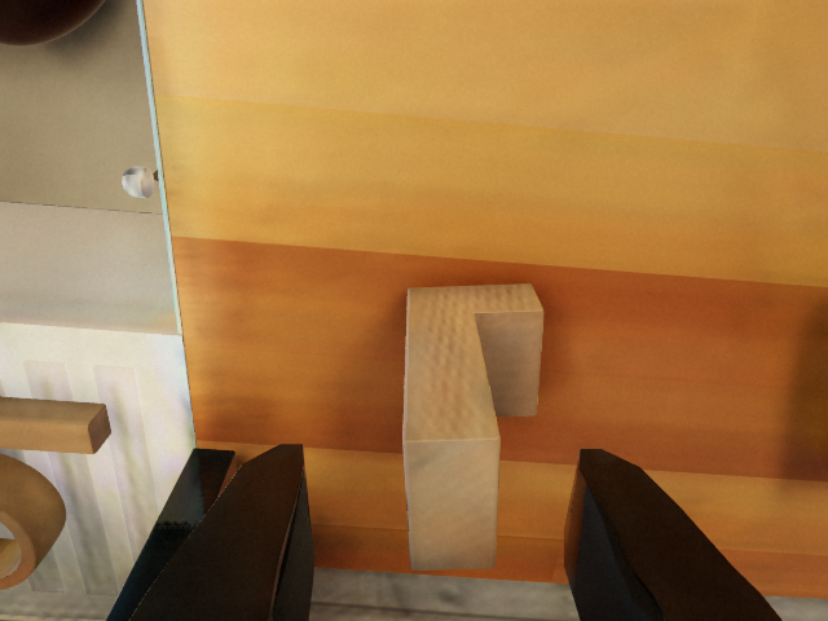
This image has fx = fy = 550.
Q: If you want to line up with the thin light wooden stick, is it a left or a right move?
A: left
Q: If you want to line up with pixel (810, 161), is it a left or a right move?
A: right
Q: If you want to line up with pixel (512, 5), is it a left or a right move?
A: right
Q: If you want to line up with pixel (580, 348), is it a left or a right move?
A: right
Q: Tool tip moves 3 cm along its heading. Still short of pixel (810, 161) afterwards? Return a boolean.
A: true
Q: Q: Based on the wrist camera image, which vertical direction must the end effector shift to point directly at pixel (810, 161)?
A: up
